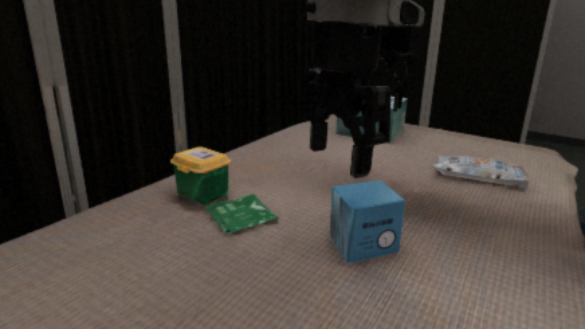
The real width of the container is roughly 0.091 m.
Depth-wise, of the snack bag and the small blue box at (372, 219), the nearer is the small blue box.
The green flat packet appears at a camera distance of 0.569 m.
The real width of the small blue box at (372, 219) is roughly 0.102 m.
